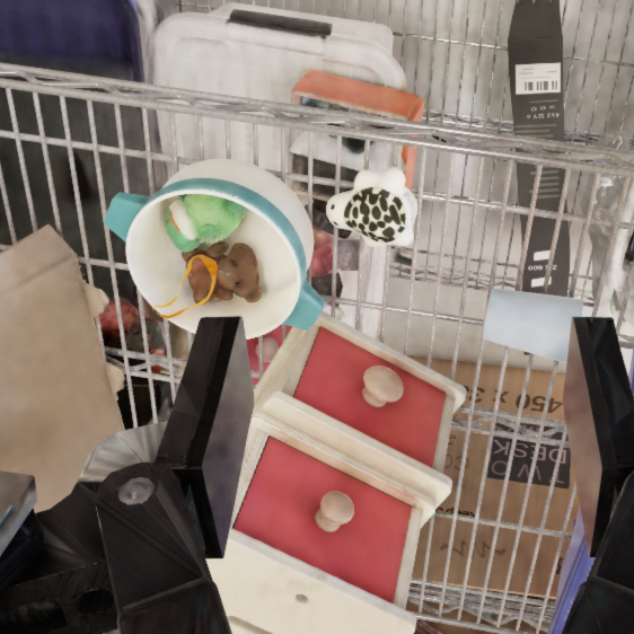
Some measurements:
[request] Can you tell me the distance from the gripper's fingers to the surface at column 266, row 582? A rough figure will do.
[reply] Approx. 45 cm
[request] What's the approach distance from the fingertips to the surface at column 231, row 548? A rough figure will do.
[reply] Approx. 23 cm
[request] Tell me whether the surface at column 231, row 548 sits left of the fingers. Return a boolean.
[reply] True
